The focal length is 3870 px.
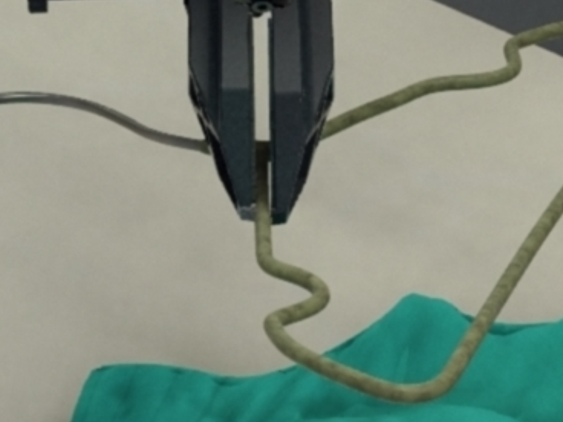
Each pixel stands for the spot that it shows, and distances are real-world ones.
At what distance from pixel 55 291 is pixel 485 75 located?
167 mm

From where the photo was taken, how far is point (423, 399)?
2.727 ft

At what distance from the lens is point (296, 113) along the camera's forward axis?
0.947 metres

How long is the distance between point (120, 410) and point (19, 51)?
0.184 m

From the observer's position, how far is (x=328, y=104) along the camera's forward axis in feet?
3.177

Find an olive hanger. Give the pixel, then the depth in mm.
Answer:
[381, 386], 832 mm

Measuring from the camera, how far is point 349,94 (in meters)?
1.190

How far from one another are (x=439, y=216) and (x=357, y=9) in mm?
100

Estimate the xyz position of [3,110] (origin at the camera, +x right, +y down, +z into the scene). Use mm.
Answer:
(-86, -31, 1199)

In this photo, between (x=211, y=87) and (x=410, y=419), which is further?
(x=410, y=419)

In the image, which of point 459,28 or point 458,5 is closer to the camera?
point 459,28

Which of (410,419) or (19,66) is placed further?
(19,66)

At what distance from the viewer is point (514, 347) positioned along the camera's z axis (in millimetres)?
1079

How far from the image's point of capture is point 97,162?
117.8cm

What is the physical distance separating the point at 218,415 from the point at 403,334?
5.6 cm

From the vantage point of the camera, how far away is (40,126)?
1193mm

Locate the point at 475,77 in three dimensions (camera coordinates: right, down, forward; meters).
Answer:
(0.052, -0.036, 1.040)

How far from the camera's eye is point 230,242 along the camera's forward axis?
114.6 centimetres
